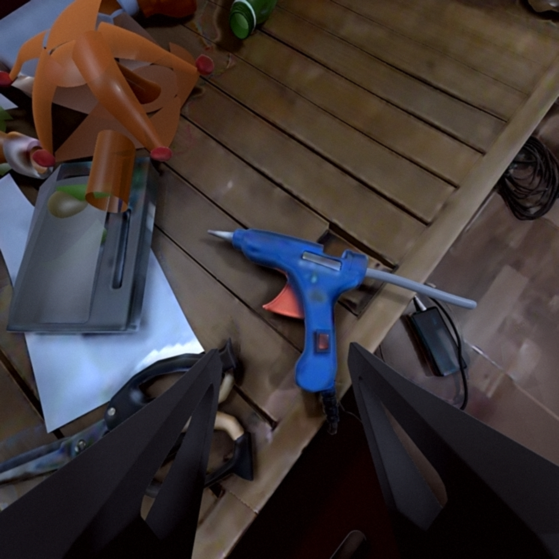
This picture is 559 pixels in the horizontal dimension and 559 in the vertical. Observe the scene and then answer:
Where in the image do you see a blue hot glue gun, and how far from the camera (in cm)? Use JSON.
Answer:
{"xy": [286, 253], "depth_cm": 16.5}

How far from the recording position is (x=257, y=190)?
0.215 m

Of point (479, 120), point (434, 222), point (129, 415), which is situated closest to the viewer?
point (129, 415)

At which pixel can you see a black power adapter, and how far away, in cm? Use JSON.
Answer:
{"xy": [419, 321], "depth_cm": 49.9}

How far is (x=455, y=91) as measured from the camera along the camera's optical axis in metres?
0.248

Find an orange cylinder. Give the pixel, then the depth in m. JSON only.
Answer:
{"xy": [116, 182], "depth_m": 0.170}

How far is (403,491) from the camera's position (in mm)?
75

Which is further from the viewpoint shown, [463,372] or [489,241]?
[489,241]

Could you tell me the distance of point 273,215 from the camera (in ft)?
0.682

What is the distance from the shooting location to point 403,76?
25.5 cm

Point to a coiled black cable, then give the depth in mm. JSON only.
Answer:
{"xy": [552, 163], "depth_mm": 609}

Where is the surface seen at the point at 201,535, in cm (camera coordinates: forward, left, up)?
(14.4, 4.9, -16.0)

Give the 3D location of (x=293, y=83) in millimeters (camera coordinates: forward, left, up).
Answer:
(255, -15, 218)

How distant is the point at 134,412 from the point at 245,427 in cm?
7.5

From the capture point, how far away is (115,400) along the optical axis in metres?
0.156

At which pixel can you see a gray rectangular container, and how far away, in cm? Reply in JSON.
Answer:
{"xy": [66, 277], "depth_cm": 16.6}

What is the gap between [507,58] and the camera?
0.857 ft

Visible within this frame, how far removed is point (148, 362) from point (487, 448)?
0.624 ft

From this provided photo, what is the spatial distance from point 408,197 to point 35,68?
1.228 ft

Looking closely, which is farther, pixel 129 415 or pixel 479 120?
pixel 479 120

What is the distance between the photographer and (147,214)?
19.3 centimetres

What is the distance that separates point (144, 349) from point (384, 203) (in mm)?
235
